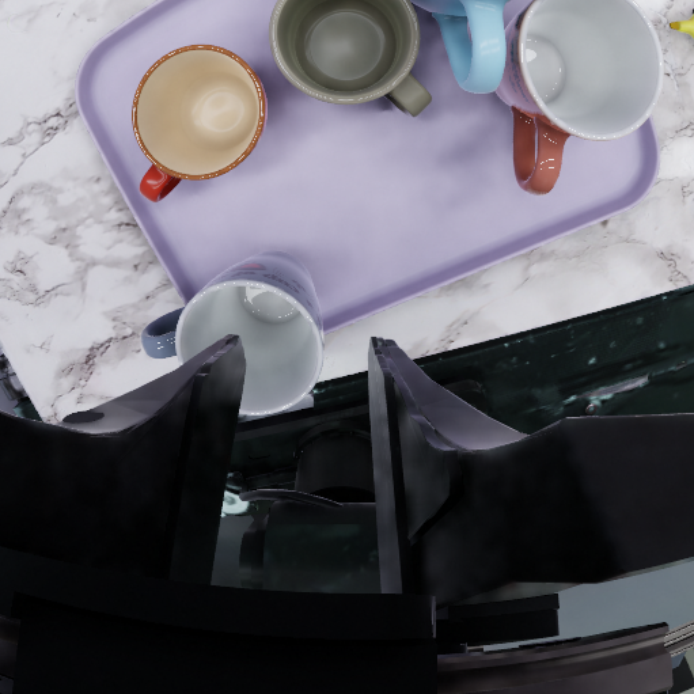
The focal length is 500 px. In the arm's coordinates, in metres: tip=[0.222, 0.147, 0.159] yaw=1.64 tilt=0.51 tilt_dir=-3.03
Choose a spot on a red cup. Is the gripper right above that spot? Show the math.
Red cup: at (177, 131)
Going straight down, the gripper lands at: (332, 220)
Offset right in the image ≈ -0.083 m
Offset up in the image ≈ 0.055 m
Image right, in the arm's axes = (cos(yaw), sin(yaw)) = (cos(1.64), sin(1.64)) = (-0.069, 0.998)
Image up, in the arm's axes = (-sin(yaw), cos(yaw)) = (-0.998, -0.069)
Move = offset right × image right + offset up × image up = -0.083 × (-0.069, 0.998) + 0.055 × (-0.998, -0.069) = (-0.049, -0.087) m
Goal = tip + move = (0.222, 0.147) + (-0.049, -0.087) = (0.173, 0.060) m
Distance to move = √((-0.049)² + (-0.087)²) = 0.100 m
Lined up (within 0.02 m)? 0.100 ≥ 0.02, so no
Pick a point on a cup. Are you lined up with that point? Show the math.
Cup: at (595, 50)
Going straight down, the gripper lands at: (332, 220)
Offset right in the image ≈ 0.131 m
Offset up in the image ≈ 0.108 m
Image right, in the arm's axes = (cos(yaw), sin(yaw)) = (cos(1.64), sin(1.64)) = (-0.069, 0.998)
Image up, in the arm's axes = (-sin(yaw), cos(yaw)) = (-0.998, -0.069)
Move = offset right × image right + offset up × image up = 0.131 × (-0.069, 0.998) + 0.108 × (-0.998, -0.069) = (-0.117, 0.123) m
Goal = tip + move = (0.222, 0.147) + (-0.117, 0.123) = (0.105, 0.270) m
Distance to move = √((-0.117)² + 0.123²) = 0.170 m
Lined up (within 0.02 m)? 0.170 ≥ 0.02, so no
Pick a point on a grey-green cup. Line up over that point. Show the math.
Grey-green cup: at (340, 38)
Going straight down, the gripper lands at: (332, 220)
Offset right in the image ≈ 0.003 m
Offset up in the image ≈ 0.105 m
Image right, in the arm's axes = (cos(yaw), sin(yaw)) = (cos(1.64), sin(1.64)) = (-0.069, 0.998)
Image up, in the arm's axes = (-sin(yaw), cos(yaw)) = (-0.998, -0.069)
Move = offset right × image right + offset up × image up = 0.003 × (-0.069, 0.998) + 0.105 × (-0.998, -0.069) = (-0.105, -0.004) m
Goal = tip + move = (0.222, 0.147) + (-0.105, -0.004) = (0.117, 0.143) m
Distance to move = √((-0.105)² + (-0.004)²) = 0.105 m
Lined up before moving (within 0.02 m)? 0.105 ≥ 0.02, so no
